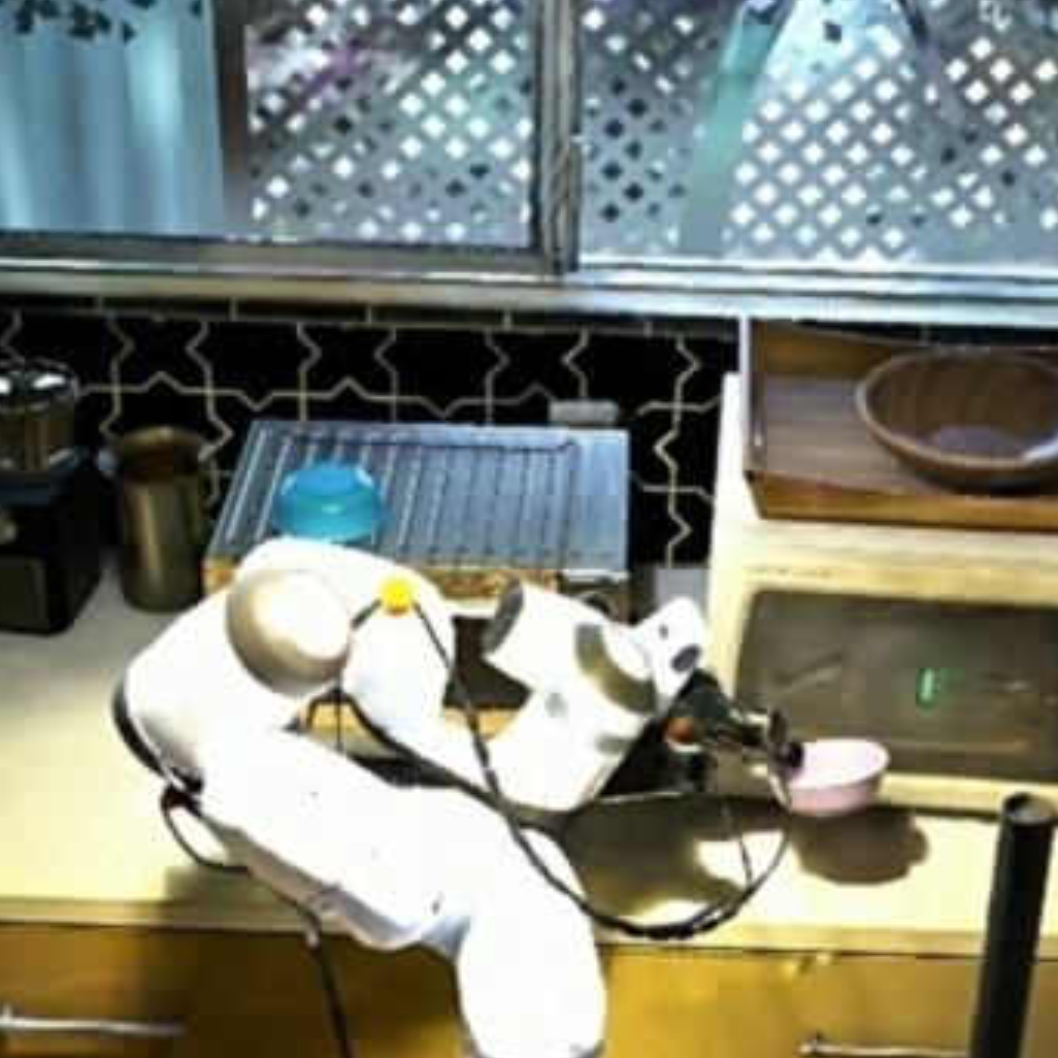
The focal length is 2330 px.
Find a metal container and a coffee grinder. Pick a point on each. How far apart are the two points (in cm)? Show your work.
Metal container: pixel (165, 542), depth ~ 262.7 cm
Coffee grinder: pixel (29, 539), depth ~ 256.0 cm
Gap in the image plane ~ 13.7 cm
Depth gap = 262.7 - 256.0 = 6.7 cm
Distance = sqrt(gap in the image plane**2 + depth gap**2) = sqrt(13.7**2 + 6.7**2) = 15.3 cm
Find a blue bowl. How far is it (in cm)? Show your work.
Location: (301, 505)
Edge pixels: (276, 501), (382, 501)
Apparent size = 382 - 276 = 106 px
Real size ~ 10.6 cm
Depth = focal length * real size / apparent size = 2330 * 10.6 / 106 = 233.0 cm
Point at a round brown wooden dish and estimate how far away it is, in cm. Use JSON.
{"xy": [976, 422], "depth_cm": 243.2}
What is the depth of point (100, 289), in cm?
264.6
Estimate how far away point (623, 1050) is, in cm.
231.7
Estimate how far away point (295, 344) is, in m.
2.653
